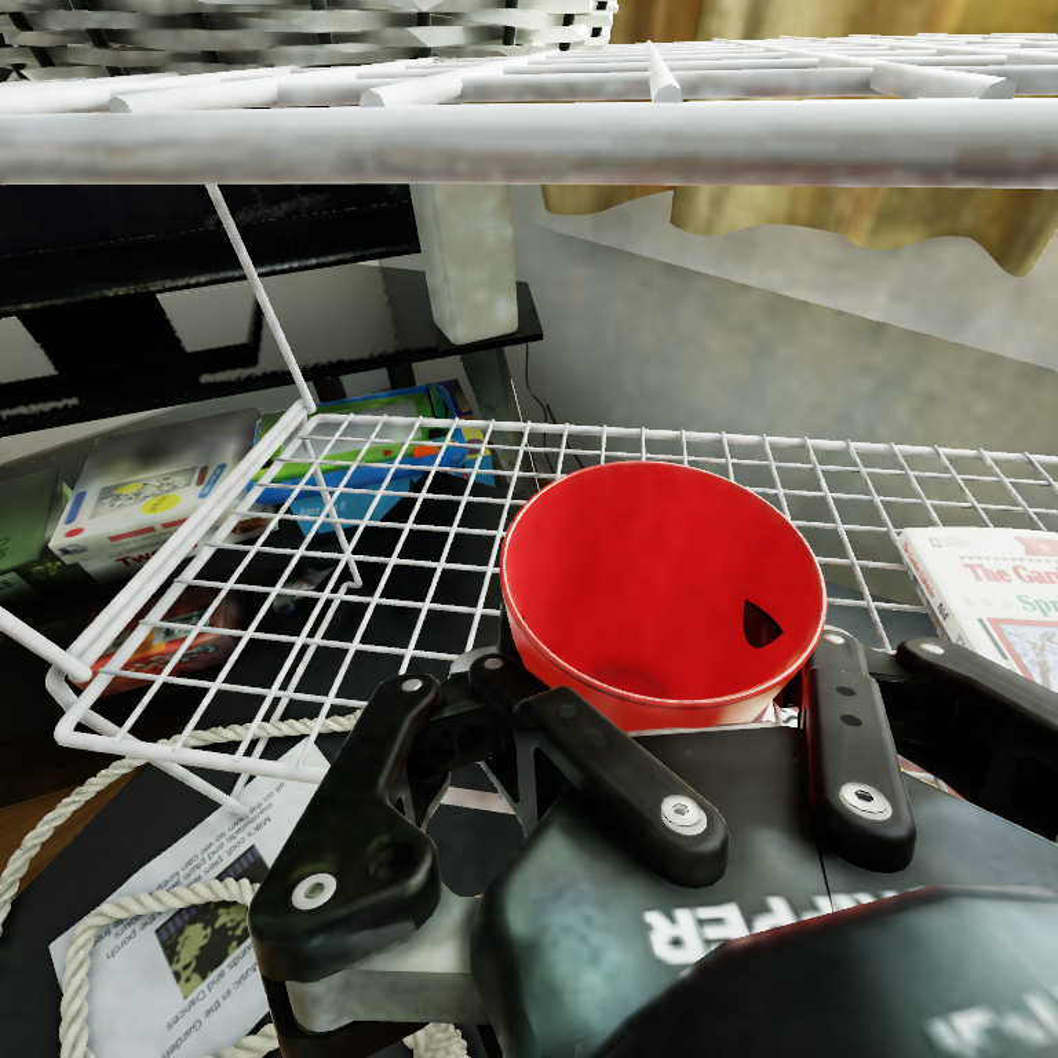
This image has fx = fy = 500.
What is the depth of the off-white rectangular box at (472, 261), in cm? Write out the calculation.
True size ≈ 11.8 cm
Edges: (424, 264), (513, 259)
Size in the image = sqrt((513 - 424)^2 + (264 - 259)^2) = 89 px
Depth = focal length * true size / size in the image = 500 * 11.8 / 89 = 66.3 cm
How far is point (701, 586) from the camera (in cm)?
16.5
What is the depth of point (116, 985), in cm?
29.7
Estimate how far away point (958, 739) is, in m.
0.115
